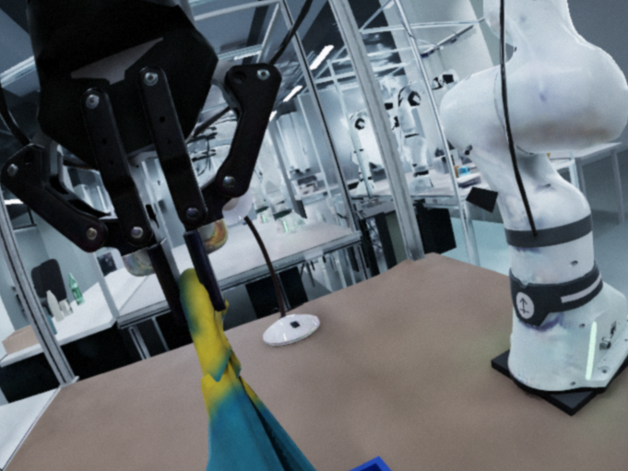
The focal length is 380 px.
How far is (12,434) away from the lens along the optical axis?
654 millimetres

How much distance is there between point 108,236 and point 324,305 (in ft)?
2.829

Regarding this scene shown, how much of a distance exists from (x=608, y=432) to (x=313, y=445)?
0.379 m

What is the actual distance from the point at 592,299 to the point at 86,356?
1.967 m

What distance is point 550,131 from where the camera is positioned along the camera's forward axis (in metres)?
0.310

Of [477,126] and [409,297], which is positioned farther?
[409,297]

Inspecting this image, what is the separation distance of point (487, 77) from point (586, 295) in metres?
0.269

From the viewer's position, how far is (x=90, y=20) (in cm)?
10.8

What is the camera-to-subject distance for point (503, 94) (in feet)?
0.985

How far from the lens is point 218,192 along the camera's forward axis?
15.4 cm

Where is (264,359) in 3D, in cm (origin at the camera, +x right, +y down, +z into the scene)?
(-10.5, 26.0, 76.9)

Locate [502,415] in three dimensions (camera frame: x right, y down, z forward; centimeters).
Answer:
(23.9, 22.1, 40.0)

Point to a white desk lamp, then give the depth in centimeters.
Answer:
(237,211), 79.9 centimeters

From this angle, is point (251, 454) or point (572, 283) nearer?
point (251, 454)

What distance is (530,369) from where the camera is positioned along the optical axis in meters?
0.404

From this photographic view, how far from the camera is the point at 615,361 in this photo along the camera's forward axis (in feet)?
1.181

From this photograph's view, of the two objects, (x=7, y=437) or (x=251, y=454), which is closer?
(x=251, y=454)

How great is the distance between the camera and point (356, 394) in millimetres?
552
